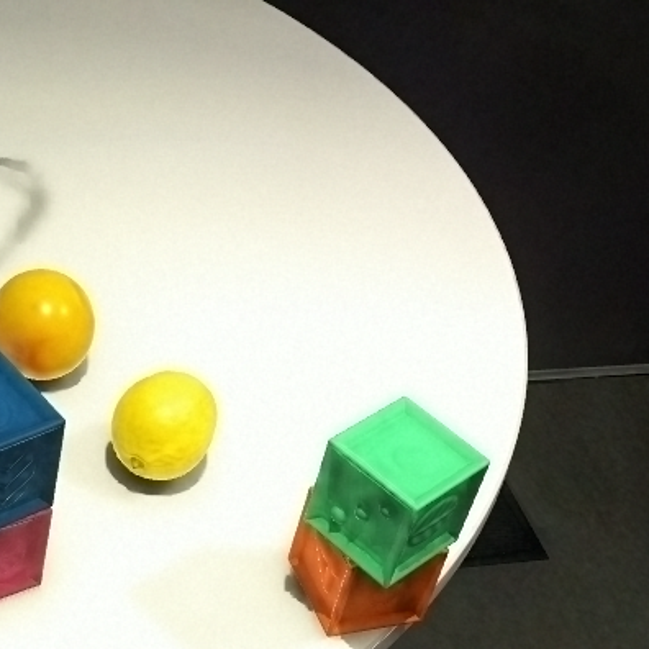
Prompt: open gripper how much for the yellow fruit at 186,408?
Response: 0.059 metres.

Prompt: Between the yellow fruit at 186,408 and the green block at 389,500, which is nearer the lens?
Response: The green block.

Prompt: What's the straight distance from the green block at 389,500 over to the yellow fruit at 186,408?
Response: 0.140 metres.

